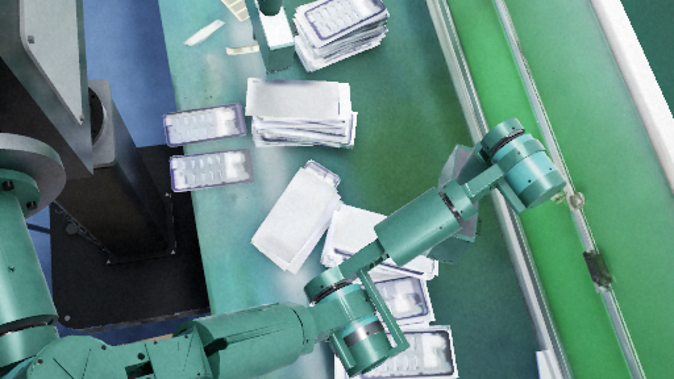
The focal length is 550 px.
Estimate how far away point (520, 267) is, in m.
1.143
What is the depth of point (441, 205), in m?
0.631
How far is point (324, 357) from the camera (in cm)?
103.6
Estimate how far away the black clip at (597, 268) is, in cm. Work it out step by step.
Physical size ≈ 6.9 cm
Opposite edges: (591, 250), (606, 291)
Size in pixels = √((606 − 591)² + (291 − 250)²) = 44 px
Distance = focal length × physical size ÷ size in pixels = 550 × 6.9 ÷ 44 = 86.2 cm
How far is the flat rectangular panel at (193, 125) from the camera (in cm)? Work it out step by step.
Physical size ≈ 16.2 cm
Opposite edges: (164, 130), (243, 118)
Size in pixels = √((243 − 164)² + (130 − 118)²) = 80 px
Distance = focal length × physical size ÷ size in pixels = 550 × 16.2 ÷ 80 = 111.4 cm
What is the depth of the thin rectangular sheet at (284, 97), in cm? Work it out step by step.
Physical size ≈ 18.2 cm
Opposite edges: (246, 96), (338, 100)
Size in pixels = √((338 − 246)² + (100 − 96)²) = 92 px
Distance = focal length × physical size ÷ size in pixels = 550 × 18.2 ÷ 92 = 108.8 cm
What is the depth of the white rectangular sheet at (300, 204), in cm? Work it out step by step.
Physical size ≈ 17.7 cm
Opposite edges: (270, 251), (318, 177)
Size in pixels = √((318 − 270)² + (251 − 177)²) = 88 px
Distance = focal length × physical size ÷ size in pixels = 550 × 17.7 ÷ 88 = 110.6 cm
